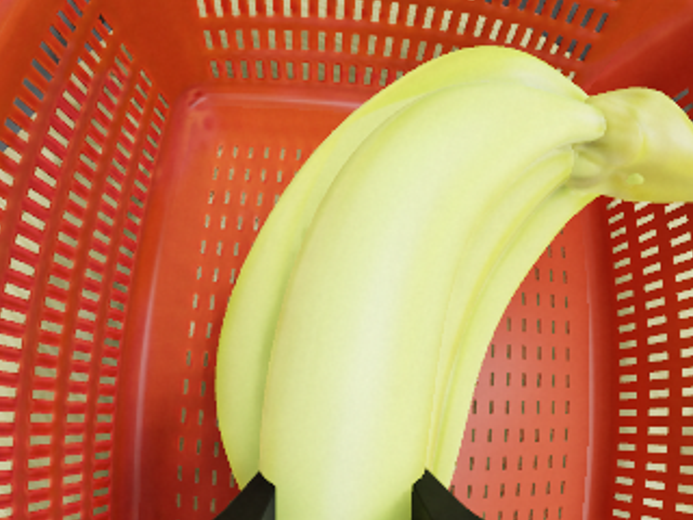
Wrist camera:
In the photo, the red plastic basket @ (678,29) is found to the right of the gripper.
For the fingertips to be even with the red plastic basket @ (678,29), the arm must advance 7.6 cm.
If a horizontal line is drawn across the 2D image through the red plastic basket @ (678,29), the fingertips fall below it.
